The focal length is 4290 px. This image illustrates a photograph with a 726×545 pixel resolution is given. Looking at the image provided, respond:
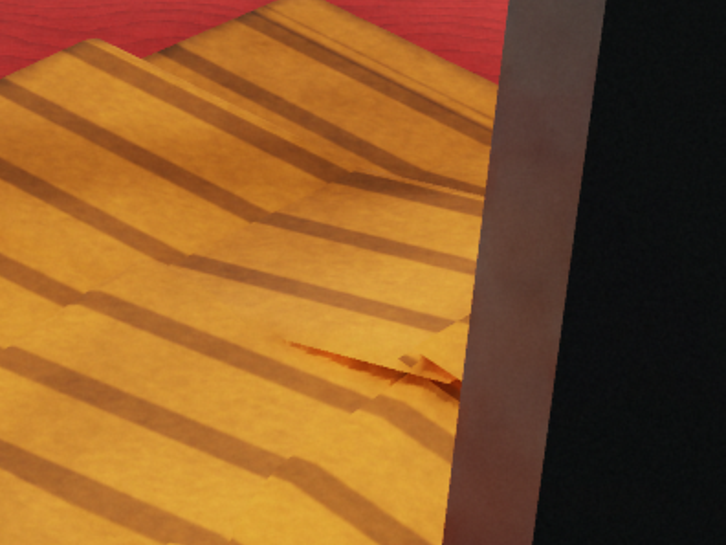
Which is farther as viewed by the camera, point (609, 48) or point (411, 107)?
point (411, 107)

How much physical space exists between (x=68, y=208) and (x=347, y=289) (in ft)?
0.231

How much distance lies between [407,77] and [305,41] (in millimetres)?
28

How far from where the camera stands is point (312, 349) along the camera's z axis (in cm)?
85.3

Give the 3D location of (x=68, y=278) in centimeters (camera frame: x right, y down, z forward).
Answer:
(-6.1, 0.1, 88.5)

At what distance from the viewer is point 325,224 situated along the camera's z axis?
0.903 meters

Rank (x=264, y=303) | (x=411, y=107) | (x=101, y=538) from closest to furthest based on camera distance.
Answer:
(x=101, y=538) → (x=264, y=303) → (x=411, y=107)

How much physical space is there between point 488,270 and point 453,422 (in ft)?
1.383

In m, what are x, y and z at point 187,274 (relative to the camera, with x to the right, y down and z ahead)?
(-0.036, 0.000, 0.885)

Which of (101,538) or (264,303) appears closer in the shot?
(101,538)

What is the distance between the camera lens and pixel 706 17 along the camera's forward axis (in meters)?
0.357

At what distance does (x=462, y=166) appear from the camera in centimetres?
95.2

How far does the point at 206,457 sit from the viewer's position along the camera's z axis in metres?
0.822

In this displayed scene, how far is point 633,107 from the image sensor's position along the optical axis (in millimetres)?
361

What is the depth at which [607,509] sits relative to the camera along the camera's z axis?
15.05 inches

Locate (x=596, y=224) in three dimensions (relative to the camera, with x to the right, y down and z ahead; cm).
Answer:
(2.0, -0.4, 36.7)

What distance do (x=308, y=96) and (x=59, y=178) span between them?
0.082 m

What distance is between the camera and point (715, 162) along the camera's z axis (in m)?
0.365

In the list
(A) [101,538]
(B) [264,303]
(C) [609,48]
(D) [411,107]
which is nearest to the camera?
(C) [609,48]

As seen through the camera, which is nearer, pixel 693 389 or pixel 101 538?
pixel 693 389

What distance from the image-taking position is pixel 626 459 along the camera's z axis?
1.246 ft

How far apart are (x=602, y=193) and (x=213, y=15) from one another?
65.4 centimetres
